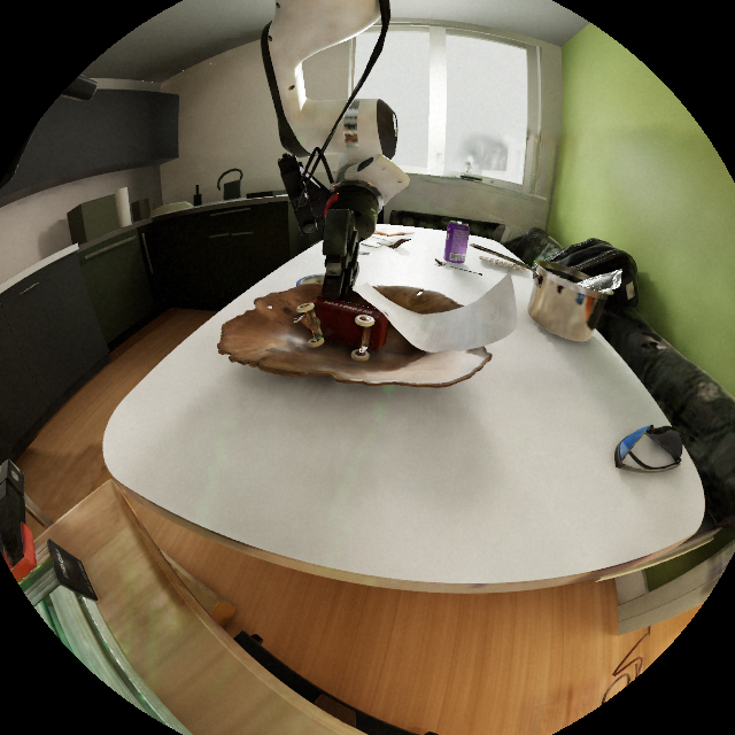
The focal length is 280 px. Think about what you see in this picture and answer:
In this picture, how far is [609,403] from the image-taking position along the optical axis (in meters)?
0.28

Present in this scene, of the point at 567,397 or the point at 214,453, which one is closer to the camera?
the point at 214,453

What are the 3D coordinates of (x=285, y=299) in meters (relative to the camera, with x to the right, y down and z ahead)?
(-0.116, -0.097, 0.381)

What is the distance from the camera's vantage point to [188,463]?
0.20m

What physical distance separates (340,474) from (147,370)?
1.89m

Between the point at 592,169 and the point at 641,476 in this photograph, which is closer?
the point at 641,476

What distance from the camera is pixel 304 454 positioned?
22.7 cm

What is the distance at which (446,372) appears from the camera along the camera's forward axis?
0.26 m

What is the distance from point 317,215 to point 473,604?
1.07 m

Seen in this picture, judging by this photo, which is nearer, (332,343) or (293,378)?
(293,378)

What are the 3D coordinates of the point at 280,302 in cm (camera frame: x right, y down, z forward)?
(-12.0, -9.0, 37.3)

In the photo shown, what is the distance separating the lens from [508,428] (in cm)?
25.5

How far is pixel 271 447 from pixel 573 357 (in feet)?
1.47

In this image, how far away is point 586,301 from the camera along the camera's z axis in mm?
368

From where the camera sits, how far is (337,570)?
5.91 inches

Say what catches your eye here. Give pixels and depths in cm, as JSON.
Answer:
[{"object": "purple soda can", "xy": [453, 236], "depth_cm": 70.4}, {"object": "crinkly wrapper", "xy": [609, 283], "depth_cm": 33.6}, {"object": "silver metal pot", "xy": [558, 304], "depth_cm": 40.2}, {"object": "white paper", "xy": [422, 330], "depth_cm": 34.9}, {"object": "toy cart", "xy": [318, 322], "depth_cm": 33.2}, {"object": "sunglasses", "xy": [672, 446], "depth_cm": 19.7}]

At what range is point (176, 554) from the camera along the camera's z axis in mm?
663

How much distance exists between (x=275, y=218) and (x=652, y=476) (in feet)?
6.40
